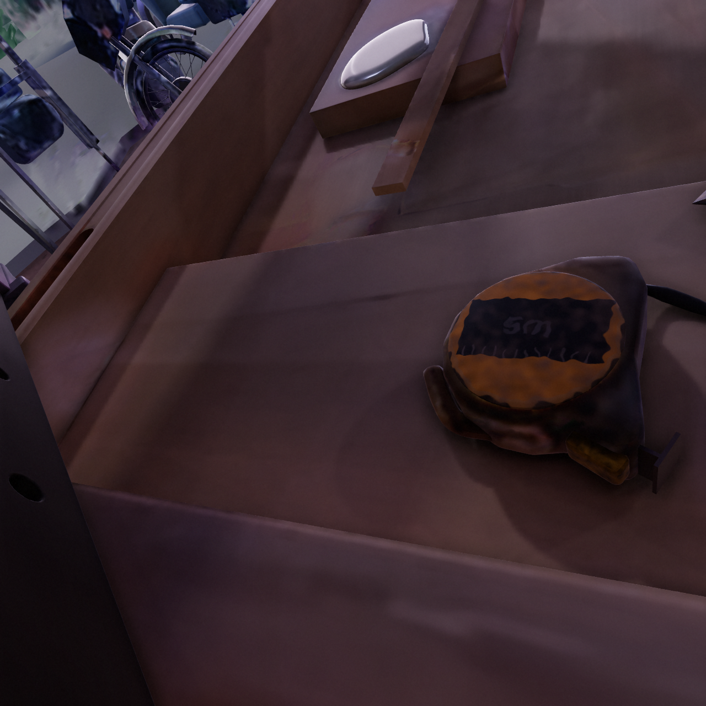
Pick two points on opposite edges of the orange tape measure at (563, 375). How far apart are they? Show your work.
Actual span ≈ 6.1 cm
Edges: (538, 454), (601, 256)
Span in pixels = √((601 - 538)² + (454 - 256)²) = 208 px
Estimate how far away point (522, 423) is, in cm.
12.9
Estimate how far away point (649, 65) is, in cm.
28.1
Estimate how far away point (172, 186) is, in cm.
32.5
